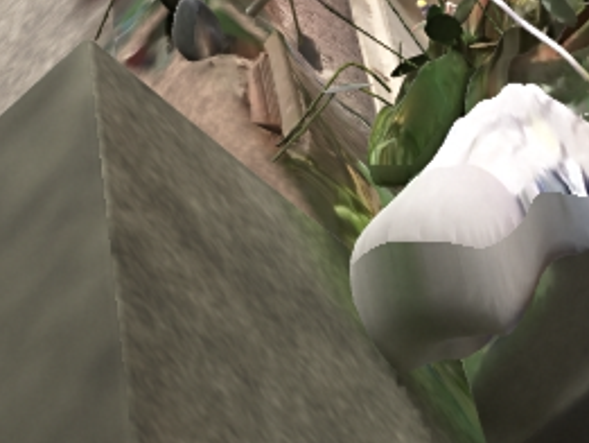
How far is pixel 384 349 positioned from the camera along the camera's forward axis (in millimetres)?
2952

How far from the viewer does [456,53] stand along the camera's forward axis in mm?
3174

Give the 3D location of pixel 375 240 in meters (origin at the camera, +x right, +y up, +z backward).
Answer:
(0.079, -0.019, -2.953)

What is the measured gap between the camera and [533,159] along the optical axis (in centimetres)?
287.1

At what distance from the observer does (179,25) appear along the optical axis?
333.7 cm

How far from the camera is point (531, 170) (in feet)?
9.366

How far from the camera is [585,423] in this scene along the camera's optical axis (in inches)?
113.74

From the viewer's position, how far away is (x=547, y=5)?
304.2cm

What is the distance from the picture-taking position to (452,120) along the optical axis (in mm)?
3139

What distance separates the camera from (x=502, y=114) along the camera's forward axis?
292.2cm

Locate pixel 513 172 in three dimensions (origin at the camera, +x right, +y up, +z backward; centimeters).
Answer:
(20.7, 4.6, -285.1)

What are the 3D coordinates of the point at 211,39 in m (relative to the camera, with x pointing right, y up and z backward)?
(-0.091, 0.199, -3.306)
